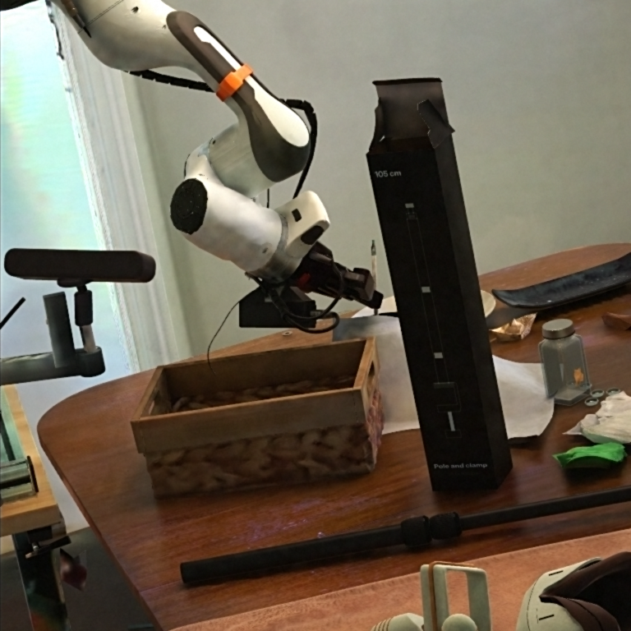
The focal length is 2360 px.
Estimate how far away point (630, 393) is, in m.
3.066
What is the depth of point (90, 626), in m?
4.582
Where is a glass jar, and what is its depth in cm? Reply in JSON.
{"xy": [559, 361], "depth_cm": 304.5}
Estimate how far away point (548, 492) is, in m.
2.822
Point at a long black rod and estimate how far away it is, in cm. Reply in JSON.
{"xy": [408, 529], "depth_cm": 273.0}
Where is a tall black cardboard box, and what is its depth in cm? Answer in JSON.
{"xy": [439, 324], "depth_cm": 280.0}
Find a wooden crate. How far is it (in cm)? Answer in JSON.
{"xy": [297, 402], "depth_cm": 295.0}
